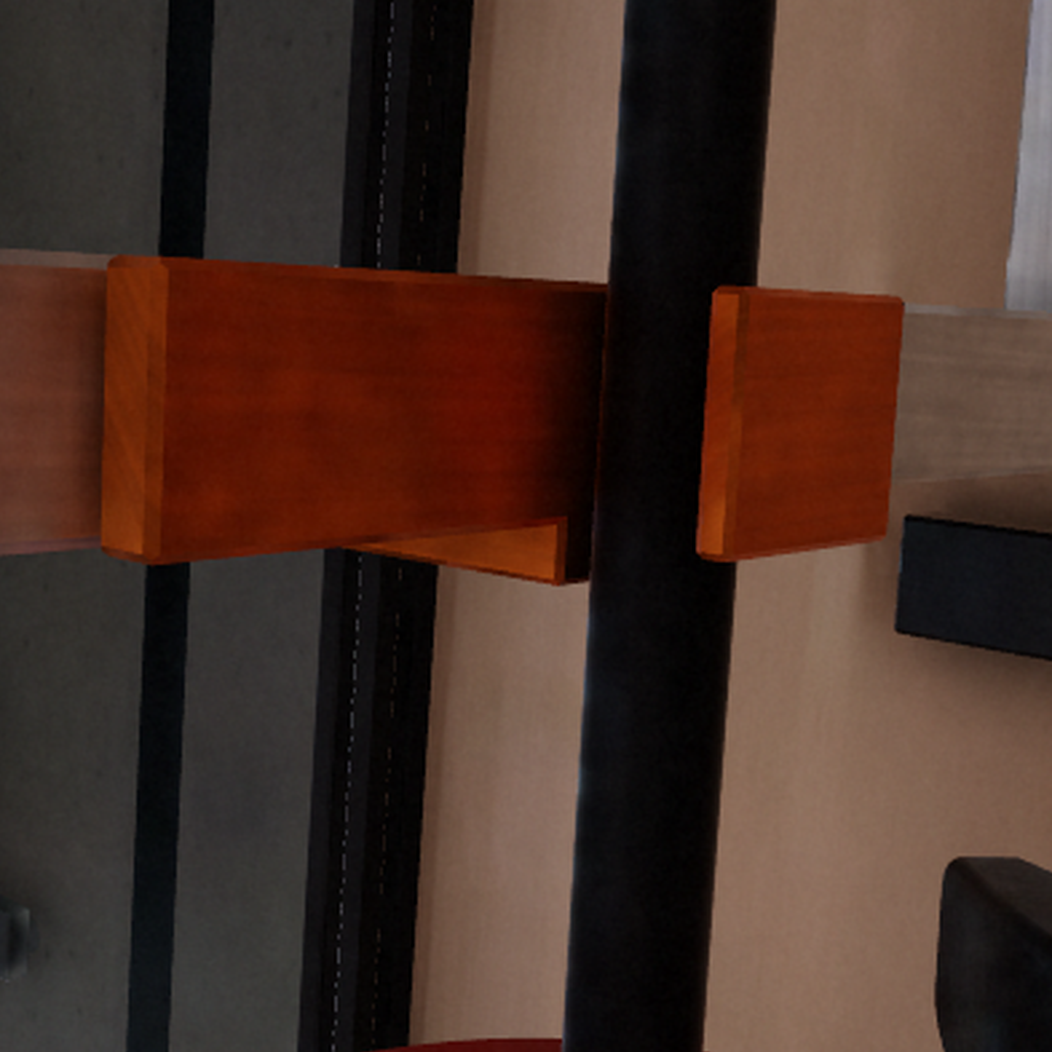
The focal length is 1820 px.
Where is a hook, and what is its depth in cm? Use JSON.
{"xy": [501, 370], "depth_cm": 14.2}
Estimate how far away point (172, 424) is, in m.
0.118
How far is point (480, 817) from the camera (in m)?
0.428
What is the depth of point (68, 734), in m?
1.992
